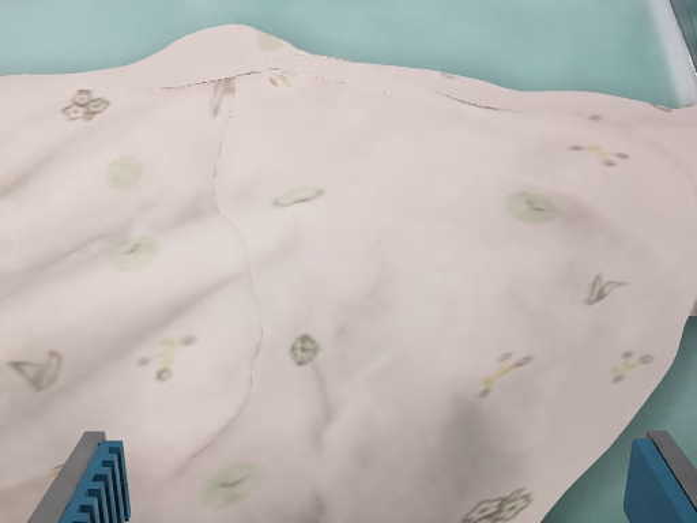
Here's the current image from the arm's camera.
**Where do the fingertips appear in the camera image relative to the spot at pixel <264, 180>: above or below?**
In the camera image, the fingertips are below the spot at pixel <264, 180>.

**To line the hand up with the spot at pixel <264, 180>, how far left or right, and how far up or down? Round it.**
0.03 m to the left and 0.03 m up.

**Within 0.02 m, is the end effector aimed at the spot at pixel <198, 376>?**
No.

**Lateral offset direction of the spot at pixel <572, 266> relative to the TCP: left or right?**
Should be right.

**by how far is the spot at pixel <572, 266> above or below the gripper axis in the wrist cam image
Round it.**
Approximately 0.01 m up.

